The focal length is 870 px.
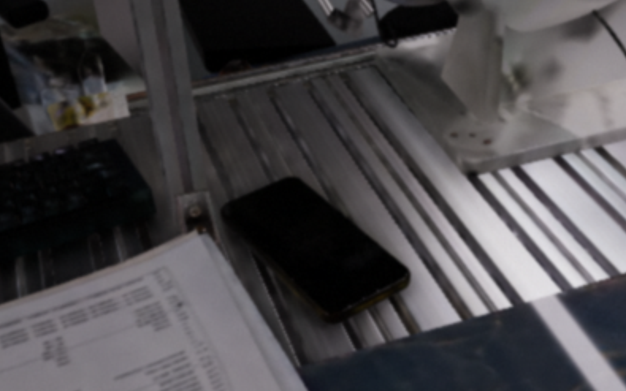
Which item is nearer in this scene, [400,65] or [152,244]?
[152,244]

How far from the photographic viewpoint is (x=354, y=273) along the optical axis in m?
0.632

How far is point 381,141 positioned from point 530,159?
0.436 feet

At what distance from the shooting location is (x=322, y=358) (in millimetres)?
583

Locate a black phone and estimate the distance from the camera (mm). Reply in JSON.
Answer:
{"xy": [279, 217], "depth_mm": 689}

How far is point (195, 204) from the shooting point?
0.685m

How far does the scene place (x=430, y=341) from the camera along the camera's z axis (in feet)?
1.932

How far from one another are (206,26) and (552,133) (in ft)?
4.082

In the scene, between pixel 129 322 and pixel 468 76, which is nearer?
pixel 129 322

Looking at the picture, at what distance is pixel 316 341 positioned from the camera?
1.955 feet

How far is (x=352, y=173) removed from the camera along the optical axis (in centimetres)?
75.4

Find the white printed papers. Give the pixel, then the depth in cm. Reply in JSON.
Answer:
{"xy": [54, 379], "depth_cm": 57.0}

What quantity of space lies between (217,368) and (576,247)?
29.0cm

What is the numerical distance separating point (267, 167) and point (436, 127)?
156 mm

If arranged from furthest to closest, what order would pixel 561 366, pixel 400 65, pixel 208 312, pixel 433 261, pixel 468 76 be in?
pixel 400 65, pixel 468 76, pixel 433 261, pixel 208 312, pixel 561 366

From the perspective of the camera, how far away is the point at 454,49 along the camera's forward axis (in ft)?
2.586

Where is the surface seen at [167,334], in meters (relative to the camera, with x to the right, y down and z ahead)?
(-0.101, 0.097, 0.595)

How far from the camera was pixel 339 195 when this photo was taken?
73.0cm

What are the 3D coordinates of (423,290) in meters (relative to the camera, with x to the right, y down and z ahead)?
(0.081, 0.070, 0.632)
